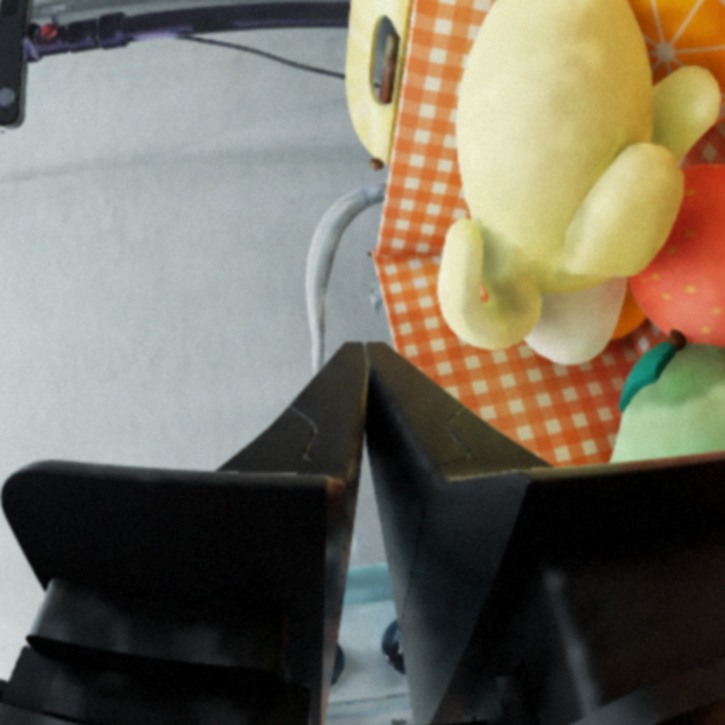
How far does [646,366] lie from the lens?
125 mm

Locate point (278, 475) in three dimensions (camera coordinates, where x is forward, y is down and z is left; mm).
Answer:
(39, 9, 6)

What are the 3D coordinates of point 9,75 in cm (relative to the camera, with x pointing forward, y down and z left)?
(36.0, -26.2, 31.8)

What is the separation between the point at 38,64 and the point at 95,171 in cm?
24.1

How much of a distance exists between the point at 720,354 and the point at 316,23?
0.448 m

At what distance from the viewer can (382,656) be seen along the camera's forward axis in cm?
20.0

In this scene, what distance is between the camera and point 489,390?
18.6 cm

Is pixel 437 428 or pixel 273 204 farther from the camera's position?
pixel 273 204

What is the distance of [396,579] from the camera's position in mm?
83

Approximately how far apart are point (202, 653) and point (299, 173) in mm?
917

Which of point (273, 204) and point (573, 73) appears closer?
point (573, 73)

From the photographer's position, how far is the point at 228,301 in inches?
35.68

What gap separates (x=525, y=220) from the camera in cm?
12.4

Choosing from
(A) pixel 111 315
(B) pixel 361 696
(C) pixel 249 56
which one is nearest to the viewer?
(B) pixel 361 696

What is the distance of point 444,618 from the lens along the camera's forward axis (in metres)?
0.058

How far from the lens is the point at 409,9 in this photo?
14.1cm

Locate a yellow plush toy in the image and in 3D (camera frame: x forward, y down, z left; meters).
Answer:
[577, 209], at (0.116, -0.035, -0.052)
